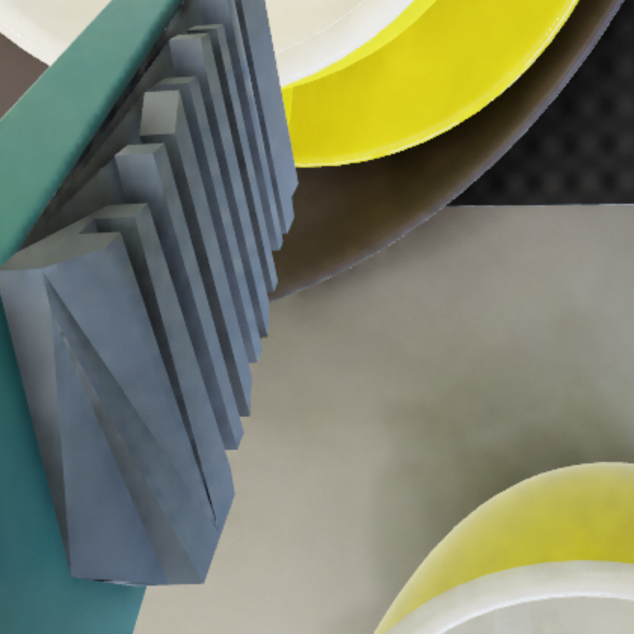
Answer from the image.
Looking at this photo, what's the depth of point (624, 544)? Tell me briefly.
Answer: The depth at point (624, 544) is 5.0 inches.
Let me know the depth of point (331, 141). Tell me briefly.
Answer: The camera sees point (331, 141) at a depth of 7.0 inches.
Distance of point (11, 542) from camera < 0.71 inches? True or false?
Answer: false
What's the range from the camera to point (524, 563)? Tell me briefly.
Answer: The camera sees point (524, 563) at a depth of 5.1 inches.
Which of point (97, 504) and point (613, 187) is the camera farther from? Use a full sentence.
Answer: Out of point (97, 504) and point (613, 187), the one further from the camera is point (613, 187).
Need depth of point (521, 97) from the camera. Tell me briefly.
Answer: Along the camera's viewing axis, point (521, 97) is 6.6 inches out.
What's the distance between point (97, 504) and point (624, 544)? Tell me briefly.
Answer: The Euclidean distance from point (97, 504) to point (624, 544) measures 3.9 inches.
